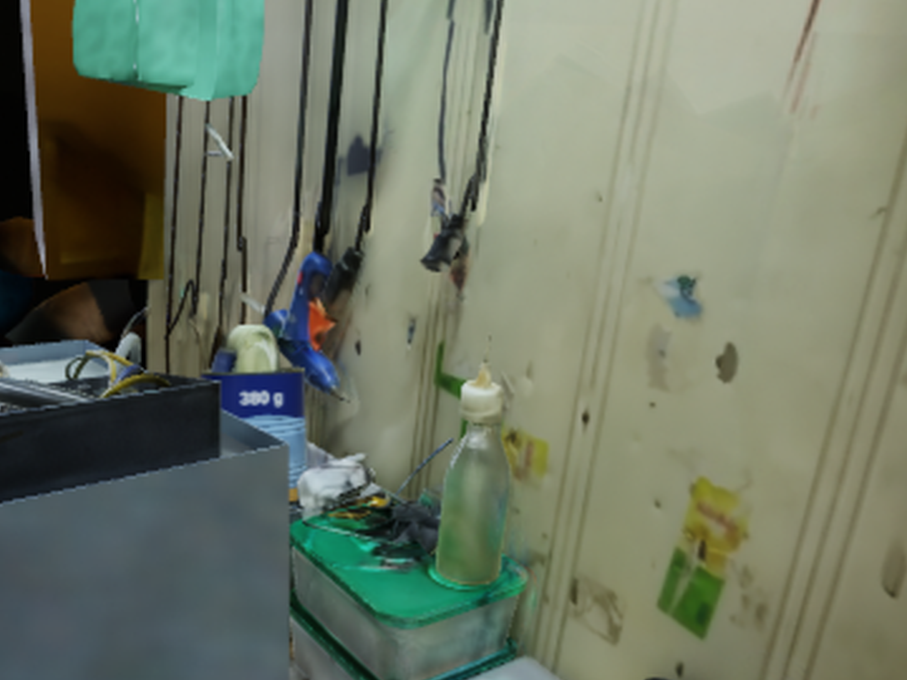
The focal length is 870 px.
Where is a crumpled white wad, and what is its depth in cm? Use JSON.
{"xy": [321, 489], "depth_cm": 82.7}
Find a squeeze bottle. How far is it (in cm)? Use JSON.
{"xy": [479, 552], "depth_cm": 69.4}
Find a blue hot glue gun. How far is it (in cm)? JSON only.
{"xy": [301, 323], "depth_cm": 93.3}
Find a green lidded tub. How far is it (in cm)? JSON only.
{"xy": [321, 643], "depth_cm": 74.5}
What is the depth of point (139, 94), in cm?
123.4
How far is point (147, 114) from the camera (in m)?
1.25
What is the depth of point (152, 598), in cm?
40.0
